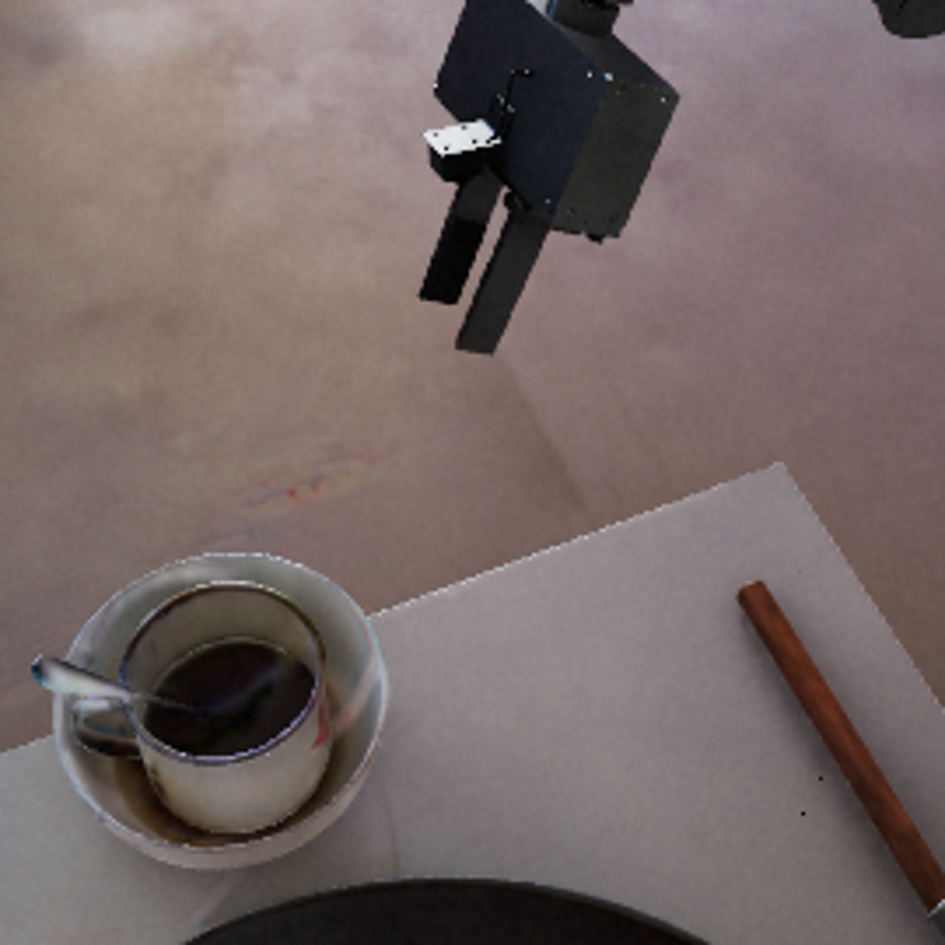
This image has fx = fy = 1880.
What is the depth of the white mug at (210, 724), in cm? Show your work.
Real span: about 13.1 cm
Edges: (157, 796), (300, 606)
Span in pixels = sqrt((300 - 157)^2 + (796 - 606)^2) = 238 px
Distance = focal length * real span / span in pixels = 1880 * 13.1 / 238 = 103.5 cm
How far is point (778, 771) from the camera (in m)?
1.093
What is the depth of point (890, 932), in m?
1.035
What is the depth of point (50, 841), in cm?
104.3
